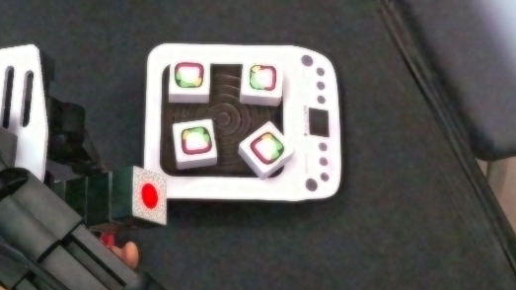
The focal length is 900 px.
Find the distance between the white sushi slice at (262, 144) and the camera. Roughly is fine.
Answer:
approx. 32in
Verify: width of the white sushi slice at (262, 144) > 0.8in? Write 1 for yes and 0 for no.
Answer:
1
With the gripper opened to 2.6in, will the white block at (186, 135) fit between the fingers? Write 1 for yes and 0 for no.
Answer:
1
Estimate how far from the lens the green block at (138, 194) is. Roughly is fine.
Answer:
approx. 25in
